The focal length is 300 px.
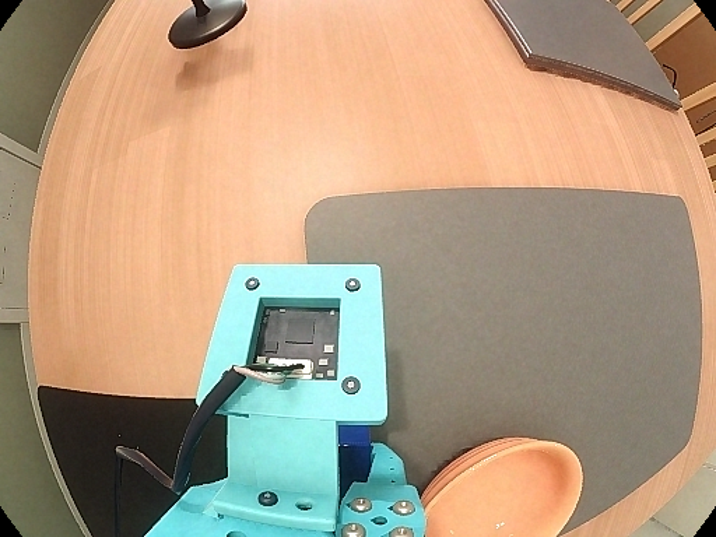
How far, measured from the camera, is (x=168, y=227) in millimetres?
167

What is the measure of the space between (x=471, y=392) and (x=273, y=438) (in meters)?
0.135

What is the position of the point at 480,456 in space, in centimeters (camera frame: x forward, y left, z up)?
(11.4, -5.9, -9.1)

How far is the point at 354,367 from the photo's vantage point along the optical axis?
6.2 centimetres

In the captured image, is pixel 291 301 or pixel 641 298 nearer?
pixel 291 301

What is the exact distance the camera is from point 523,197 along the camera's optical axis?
16.7 cm

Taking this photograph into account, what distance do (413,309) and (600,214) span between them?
165mm

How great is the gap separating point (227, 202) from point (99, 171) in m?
0.142

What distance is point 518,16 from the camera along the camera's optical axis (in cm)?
17.8

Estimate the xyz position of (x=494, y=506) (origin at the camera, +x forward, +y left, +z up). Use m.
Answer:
(0.134, -0.089, -0.155)

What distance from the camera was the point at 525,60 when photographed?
18.3 cm

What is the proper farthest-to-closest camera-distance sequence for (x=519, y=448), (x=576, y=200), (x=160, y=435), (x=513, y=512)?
(x=576, y=200)
(x=160, y=435)
(x=513, y=512)
(x=519, y=448)

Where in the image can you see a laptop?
(592,51)

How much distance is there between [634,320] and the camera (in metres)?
0.158

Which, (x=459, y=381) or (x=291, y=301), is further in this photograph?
(x=459, y=381)

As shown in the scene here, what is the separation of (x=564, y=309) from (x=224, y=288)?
0.701 ft

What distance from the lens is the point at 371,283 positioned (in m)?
0.077

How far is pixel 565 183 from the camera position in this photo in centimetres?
17.4
